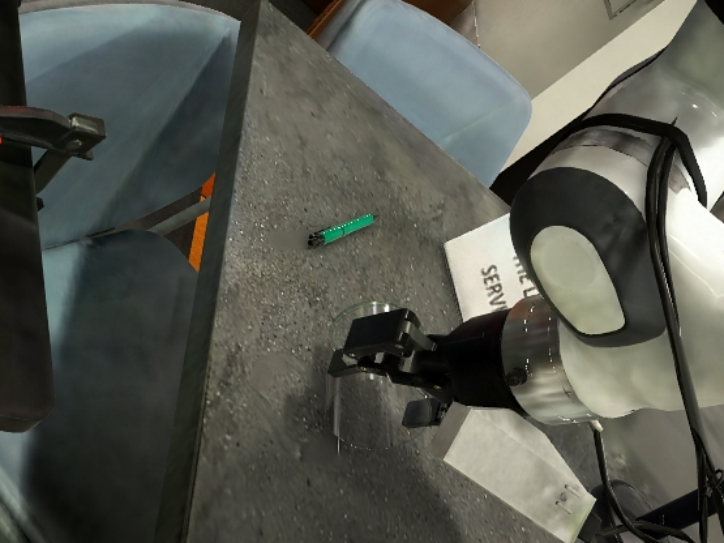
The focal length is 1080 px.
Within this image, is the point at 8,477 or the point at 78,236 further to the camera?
the point at 78,236

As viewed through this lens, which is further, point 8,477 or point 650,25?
point 650,25

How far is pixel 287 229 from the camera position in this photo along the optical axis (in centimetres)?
95.4

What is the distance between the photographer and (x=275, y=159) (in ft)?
3.291

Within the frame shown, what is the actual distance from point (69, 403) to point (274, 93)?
0.404m

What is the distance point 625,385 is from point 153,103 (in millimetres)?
717

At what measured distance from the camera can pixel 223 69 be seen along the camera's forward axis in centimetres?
125.2

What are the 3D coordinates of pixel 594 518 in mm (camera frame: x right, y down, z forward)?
(156, 166, 726)

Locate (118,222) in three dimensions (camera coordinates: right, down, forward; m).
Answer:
(-0.308, -0.062, 1.354)

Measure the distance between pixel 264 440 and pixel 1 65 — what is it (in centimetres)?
32.2

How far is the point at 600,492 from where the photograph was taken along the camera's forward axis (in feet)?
3.574

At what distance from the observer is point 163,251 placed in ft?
4.544

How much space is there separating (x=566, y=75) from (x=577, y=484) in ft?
6.931

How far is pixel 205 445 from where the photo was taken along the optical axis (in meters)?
0.730

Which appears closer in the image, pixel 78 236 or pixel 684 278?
pixel 684 278

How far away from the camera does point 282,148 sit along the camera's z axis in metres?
1.024

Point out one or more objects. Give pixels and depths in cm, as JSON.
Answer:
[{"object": "green pen", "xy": [326, 232], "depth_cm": 97.6}]

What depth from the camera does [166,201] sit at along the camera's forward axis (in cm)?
136.5
